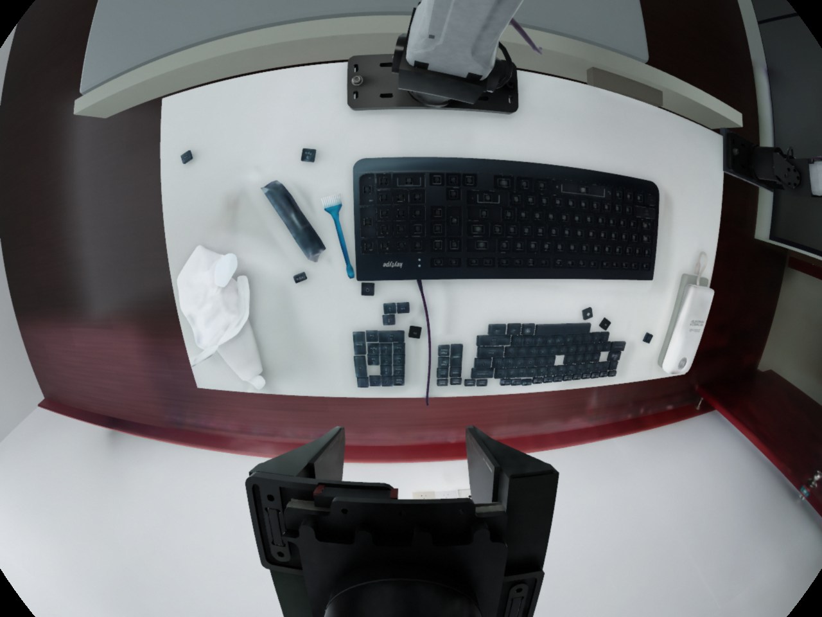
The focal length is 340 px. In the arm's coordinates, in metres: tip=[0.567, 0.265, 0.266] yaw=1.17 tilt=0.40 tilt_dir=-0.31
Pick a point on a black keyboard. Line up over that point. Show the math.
Black keyboard: pixel (454, 236)
Where the gripper would land: (402, 311)
Error right in the image ≈ 0.062 m
Error up in the image ≈ 0.096 m
Image right, in the arm's axes = (cos(yaw), sin(yaw)) = (cos(1.17), sin(1.17)) = (0.390, 0.921)
Image up, in the arm's axes = (-sin(yaw), cos(yaw)) = (-0.921, 0.390)
Move = error right * image right + error up * image up = 0.062 * (0.390, 0.921) + 0.096 * (-0.921, 0.390) = (-0.064, 0.095) m
Target = tip + move = (0.567, 0.265) + (-0.064, 0.095) = (0.503, 0.360) m
Length of the move = sqrt((-0.064)^2 + 0.095^2) = 0.115 m
Lined up to begin with (within 0.02 m)? 0.115 >= 0.02, so no
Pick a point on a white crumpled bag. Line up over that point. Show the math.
White crumpled bag: pixel (214, 285)
Where the gripper would land: (402, 311)
Error right in the image ≈ -0.241 m
Error up in the image ≈ 0.047 m
Image right, in the arm's axes = (cos(yaw), sin(yaw)) = (cos(1.17), sin(1.17)) = (0.390, 0.921)
Image up, in the arm's axes = (-sin(yaw), cos(yaw)) = (-0.921, 0.390)
Move = error right * image right + error up * image up = -0.241 * (0.390, 0.921) + 0.047 * (-0.921, 0.390) = (-0.137, -0.204) m
Target = tip + move = (0.567, 0.265) + (-0.137, -0.204) = (0.430, 0.061) m
Length of the move = sqrt((-0.137)^2 + (-0.204)^2) = 0.246 m
Lined up to begin with (within 0.02 m)? 0.246 >= 0.02, so no
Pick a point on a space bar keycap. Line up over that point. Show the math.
Space bar keycap: pixel (560, 327)
Where the gripper would land: (402, 311)
Error right in the image ≈ 0.222 m
Error up in the image ≈ -0.026 m
Image right, in the arm's axes = (cos(yaw), sin(yaw)) = (cos(1.17), sin(1.17)) = (0.390, 0.921)
Image up, in the arm's axes = (-sin(yaw), cos(yaw)) = (-0.921, 0.390)
Move = error right * image right + error up * image up = 0.222 * (0.390, 0.921) + (-0.026) * (-0.921, 0.390) = (0.111, 0.194) m
Target = tip + move = (0.567, 0.265) + (0.111, 0.194) = (0.678, 0.459) m
Length of the move = sqrt(0.111^2 + 0.194^2) = 0.224 m
Lined up to begin with (within 0.02 m)? 0.224 >= 0.02, so no
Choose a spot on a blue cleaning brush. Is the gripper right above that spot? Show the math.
Blue cleaning brush: pixel (332, 212)
Where the gripper would land: (402, 311)
Error right in the image ≈ -0.084 m
Error up in the image ≈ 0.125 m
Image right, in the arm's axes = (cos(yaw), sin(yaw)) = (cos(1.17), sin(1.17)) = (0.390, 0.921)
Image up, in the arm's axes = (-sin(yaw), cos(yaw)) = (-0.921, 0.390)
Move = error right * image right + error up * image up = -0.084 * (0.390, 0.921) + 0.125 * (-0.921, 0.390) = (-0.148, -0.029) m
Target = tip + move = (0.567, 0.265) + (-0.148, -0.029) = (0.419, 0.236) m
Length of the move = sqrt((-0.148)^2 + (-0.029)^2) = 0.151 m
Lined up (within 0.02 m)? 0.151 >= 0.02, so no
